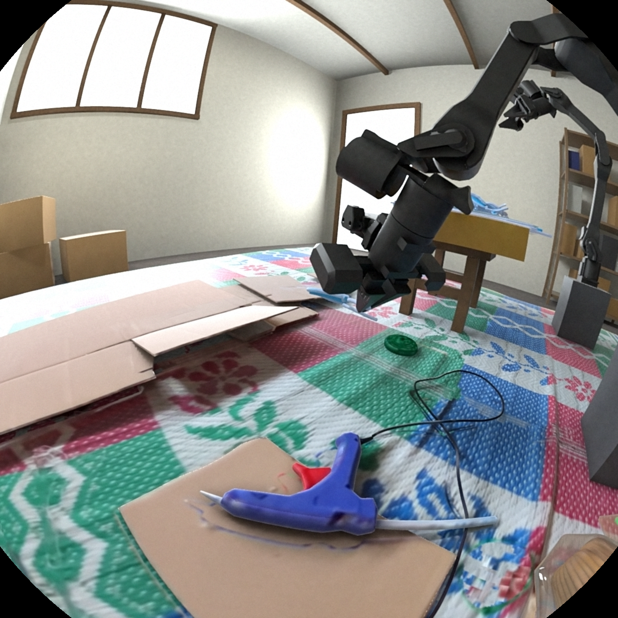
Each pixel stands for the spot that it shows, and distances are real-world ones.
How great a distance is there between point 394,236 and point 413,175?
68 millimetres

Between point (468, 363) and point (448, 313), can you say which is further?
point (448, 313)

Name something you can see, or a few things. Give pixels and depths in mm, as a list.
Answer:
- blue hot glue gun (337, 497): 168 mm
- white glue stick (462, 523): 146 mm
- black power cord (457, 471): 199 mm
- flattened cardboard box (156, 321): 446 mm
- dark green disc (399, 342): 463 mm

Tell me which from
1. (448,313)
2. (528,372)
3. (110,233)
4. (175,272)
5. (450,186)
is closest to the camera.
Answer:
(450,186)

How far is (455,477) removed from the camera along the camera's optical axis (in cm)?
20.6

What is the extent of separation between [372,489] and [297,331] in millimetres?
345

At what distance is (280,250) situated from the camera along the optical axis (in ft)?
4.636

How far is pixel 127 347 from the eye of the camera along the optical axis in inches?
13.76

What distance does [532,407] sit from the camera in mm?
295

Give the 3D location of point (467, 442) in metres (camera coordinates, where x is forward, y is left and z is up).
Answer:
(0.250, -0.186, -0.157)

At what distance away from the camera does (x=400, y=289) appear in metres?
0.329

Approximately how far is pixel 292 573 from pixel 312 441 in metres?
0.146

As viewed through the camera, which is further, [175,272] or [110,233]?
[110,233]

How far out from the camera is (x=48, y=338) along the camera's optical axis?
12.89 inches

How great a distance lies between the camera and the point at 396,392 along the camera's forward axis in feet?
1.139

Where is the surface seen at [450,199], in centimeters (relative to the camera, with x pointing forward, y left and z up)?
(21.6, -13.4, 10.4)

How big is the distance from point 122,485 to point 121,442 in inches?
2.27

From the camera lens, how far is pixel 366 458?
238mm
